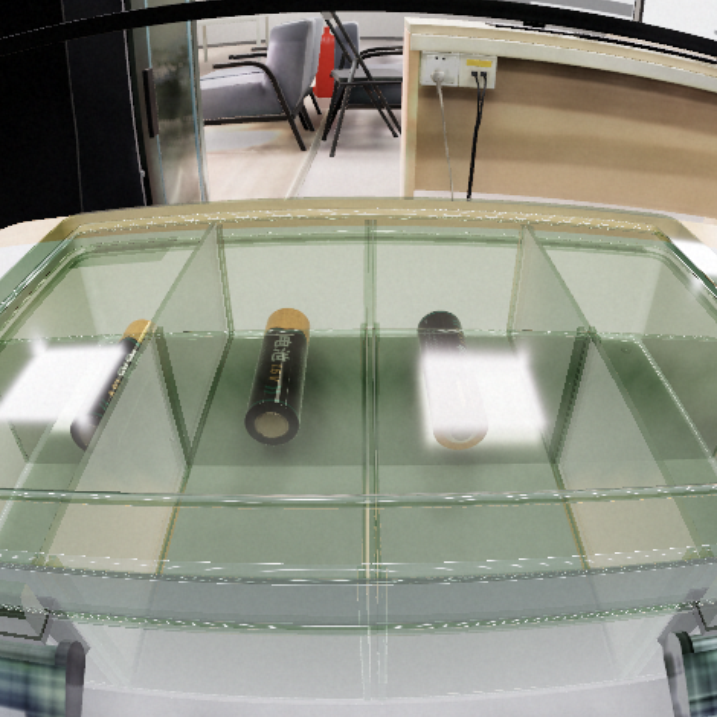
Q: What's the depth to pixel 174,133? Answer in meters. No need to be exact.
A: It's roughly 1.52m from the lens.
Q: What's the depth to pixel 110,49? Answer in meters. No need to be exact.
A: It's roughly 1.11m from the lens.
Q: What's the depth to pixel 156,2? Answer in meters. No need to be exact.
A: It's roughly 1.27m from the lens.
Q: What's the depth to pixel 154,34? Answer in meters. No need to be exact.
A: It's roughly 1.29m from the lens.
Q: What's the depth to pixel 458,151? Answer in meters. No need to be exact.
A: It's roughly 1.42m from the lens.
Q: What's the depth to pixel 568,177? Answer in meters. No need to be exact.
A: It's roughly 1.44m from the lens.
